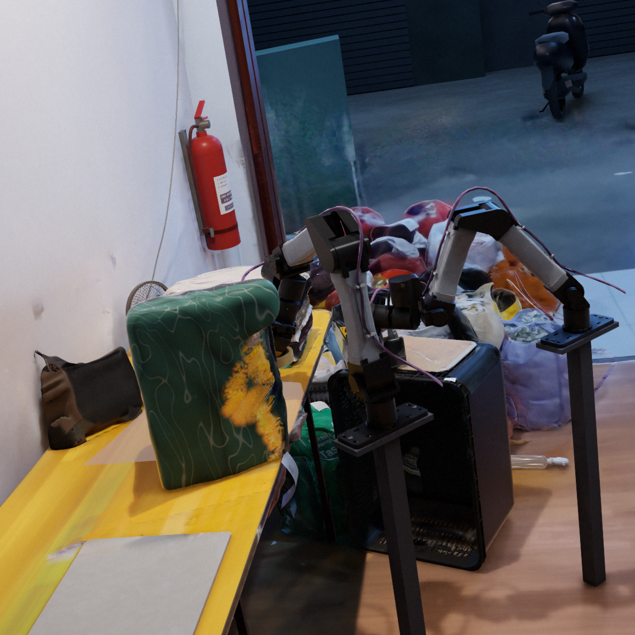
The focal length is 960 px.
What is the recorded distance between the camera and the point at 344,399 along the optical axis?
2.780 meters

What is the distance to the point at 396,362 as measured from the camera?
2652 mm

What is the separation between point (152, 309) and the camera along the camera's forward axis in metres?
1.793

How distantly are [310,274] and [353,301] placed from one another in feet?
6.976

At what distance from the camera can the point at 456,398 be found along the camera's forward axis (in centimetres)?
288.6

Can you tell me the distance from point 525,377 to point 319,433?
800 millimetres

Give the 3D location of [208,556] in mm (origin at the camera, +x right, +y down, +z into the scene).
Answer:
(-186, 409, 1643)

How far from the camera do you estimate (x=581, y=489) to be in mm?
2465

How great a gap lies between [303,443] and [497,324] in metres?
0.853

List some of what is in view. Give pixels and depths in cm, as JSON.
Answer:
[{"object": "clear spray bottle", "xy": [515, 461], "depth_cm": 316.1}, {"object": "fabric bag", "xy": [110, 377], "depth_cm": 223.5}, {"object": "green rectangular pack", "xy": [237, 393], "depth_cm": 186.9}]

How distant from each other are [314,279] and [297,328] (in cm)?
165.5

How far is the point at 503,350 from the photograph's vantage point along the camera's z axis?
10.992ft

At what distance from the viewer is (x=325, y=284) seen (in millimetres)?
4041

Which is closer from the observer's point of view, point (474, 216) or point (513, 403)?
point (474, 216)

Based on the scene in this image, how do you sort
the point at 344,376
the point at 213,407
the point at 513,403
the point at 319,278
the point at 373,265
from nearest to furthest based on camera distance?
1. the point at 213,407
2. the point at 344,376
3. the point at 513,403
4. the point at 319,278
5. the point at 373,265

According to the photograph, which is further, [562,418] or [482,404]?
[562,418]

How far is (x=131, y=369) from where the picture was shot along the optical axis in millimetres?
2320

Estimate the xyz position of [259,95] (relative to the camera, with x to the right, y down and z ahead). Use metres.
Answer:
(-0.233, -0.896, 3.865)
